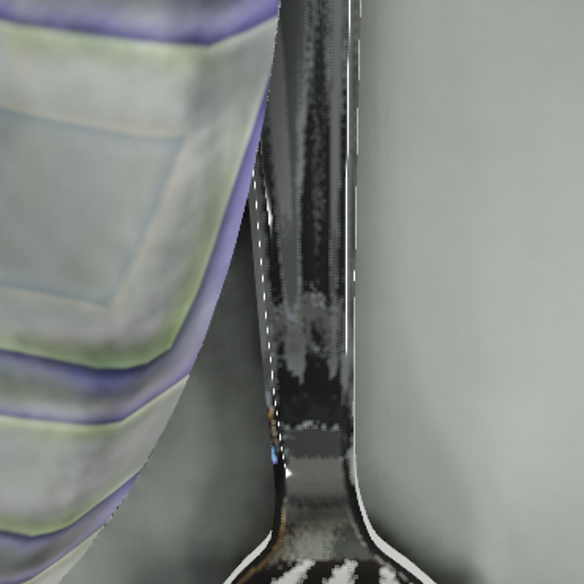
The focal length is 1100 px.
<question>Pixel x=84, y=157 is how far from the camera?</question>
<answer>5 centimeters.</answer>
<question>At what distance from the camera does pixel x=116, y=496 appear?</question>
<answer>6 centimeters.</answer>
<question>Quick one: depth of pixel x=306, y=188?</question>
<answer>8 centimeters.</answer>
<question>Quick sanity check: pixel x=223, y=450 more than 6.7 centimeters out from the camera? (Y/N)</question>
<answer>Y.</answer>
